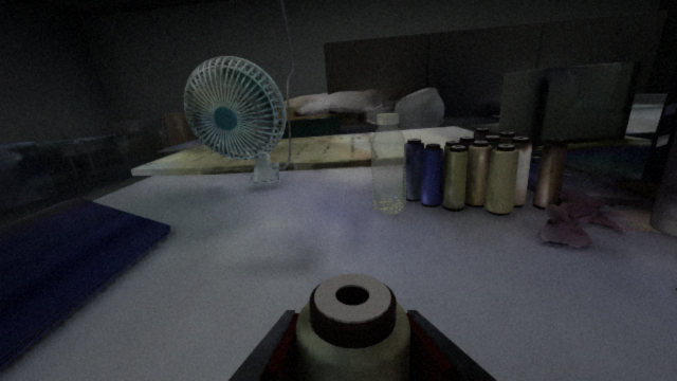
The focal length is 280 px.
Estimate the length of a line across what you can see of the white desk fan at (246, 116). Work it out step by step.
Actual span ~ 21.9 cm
Opposite edges: (213, 151), (277, 86)
Span in the image = sqrt((277 - 213)**2 + (151 - 86)**2) = 91 px
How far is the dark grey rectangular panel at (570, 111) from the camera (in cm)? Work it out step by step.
Actual span ~ 23.5 cm
Opposite edges: (567, 66), (573, 143)
Span in the image = sqrt((573 - 567)**2 + (143 - 66)**2) = 77 px
Distance = focal length * actual span / span in the image = 280 * 23.5 / 77 = 85.5 cm
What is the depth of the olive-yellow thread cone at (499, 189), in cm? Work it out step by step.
Actual span ~ 12.7 cm
Opposite edges: (497, 215), (505, 144)
Span in the image = sqrt((505 - 497)**2 + (215 - 144)**2) = 71 px
Distance = focal length * actual span / span in the image = 280 * 12.7 / 71 = 50.1 cm
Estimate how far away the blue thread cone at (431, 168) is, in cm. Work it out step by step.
Actual span ~ 12.4 cm
Opposite edges: (430, 207), (432, 144)
Span in the image = sqrt((432 - 430)**2 + (207 - 144)**2) = 63 px
Distance = focal length * actual span / span in the image = 280 * 12.4 / 63 = 55.1 cm
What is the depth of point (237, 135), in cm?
61.7
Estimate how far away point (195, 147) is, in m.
1.377
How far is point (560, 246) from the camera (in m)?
0.397
